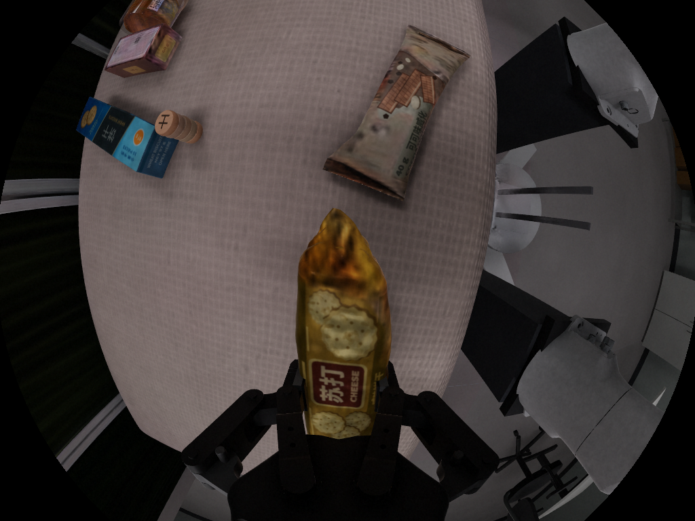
### If we only count the gripper's forward direction, how far is the pink-purple box at (157, 62) from the fingertips? A rough figure will do. Use a full sentence.
Along the tool axis, the pink-purple box at (157, 62) sits beyond the tool tip by 7 cm.

### How far left or right of the fingertips is the blue cookie box at (132, 136)? A rough figure will do. Use a full sentence.
Laterally, the blue cookie box at (132, 136) lies away from the gripper tips by 22 cm left.

### If we only count the gripper's forward direction, how far is the blue cookie box at (132, 136) from the fingertips? A rough figure will do. Use a full sentence.
The remaining forward travel before the fingers are even with the blue cookie box at (132, 136) is 5 cm.

